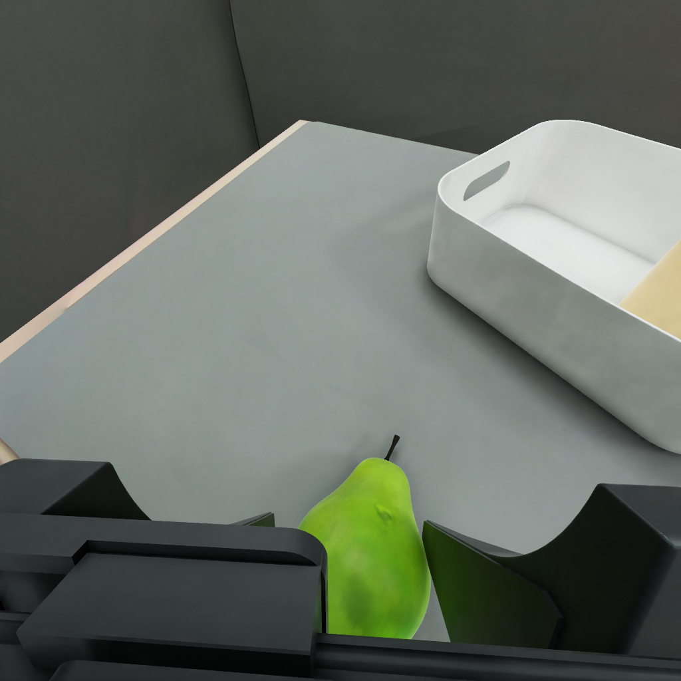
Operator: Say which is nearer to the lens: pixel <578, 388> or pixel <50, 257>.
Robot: Pixel <578, 388>
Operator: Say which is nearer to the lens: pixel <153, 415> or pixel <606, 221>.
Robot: Pixel <153, 415>
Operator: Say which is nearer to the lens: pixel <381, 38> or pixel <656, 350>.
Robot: Pixel <656, 350>
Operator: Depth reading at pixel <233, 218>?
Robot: 359 millimeters
